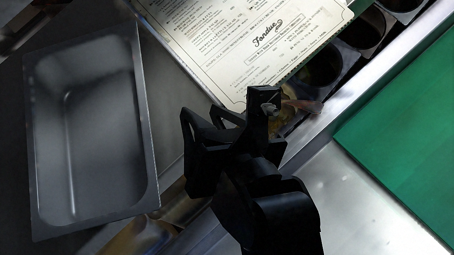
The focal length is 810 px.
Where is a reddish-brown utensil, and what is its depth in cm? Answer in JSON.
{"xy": [309, 107], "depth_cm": 133.0}
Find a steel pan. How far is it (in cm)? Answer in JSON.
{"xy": [87, 131], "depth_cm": 104.9}
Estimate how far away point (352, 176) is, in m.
1.351
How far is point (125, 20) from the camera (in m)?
1.107
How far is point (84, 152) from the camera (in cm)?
103.7
